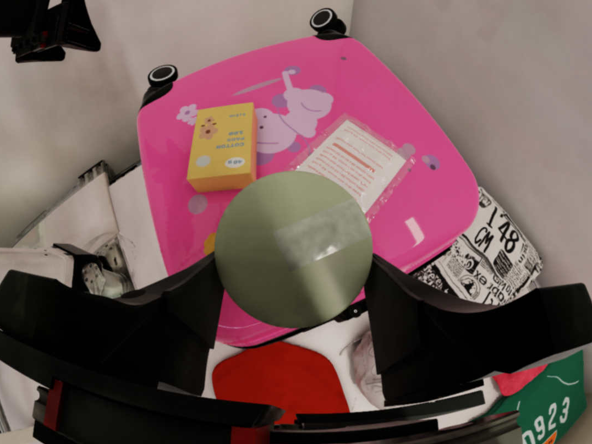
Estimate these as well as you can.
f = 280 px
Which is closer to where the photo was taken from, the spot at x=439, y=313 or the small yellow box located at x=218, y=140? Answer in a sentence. Comparing how far the spot at x=439, y=313 and the small yellow box located at x=218, y=140 are from the camera, the nearer is the spot at x=439, y=313.
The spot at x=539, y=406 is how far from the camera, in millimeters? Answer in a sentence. The distance between the lens and the spot at x=539, y=406 is 323 mm.
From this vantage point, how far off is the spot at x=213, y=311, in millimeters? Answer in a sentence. In this image, the depth of the spot at x=213, y=311 is roughly 124 mm.
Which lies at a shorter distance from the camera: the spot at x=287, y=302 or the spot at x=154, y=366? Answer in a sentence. Between the spot at x=154, y=366 and the spot at x=287, y=302, the nearer to the camera turns out to be the spot at x=154, y=366.
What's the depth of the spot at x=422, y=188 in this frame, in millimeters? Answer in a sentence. In camera coordinates, the spot at x=422, y=188 has a depth of 281 mm.
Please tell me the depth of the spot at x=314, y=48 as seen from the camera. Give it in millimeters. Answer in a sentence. The z-distance from the camera to the spot at x=314, y=48 is 370 mm.
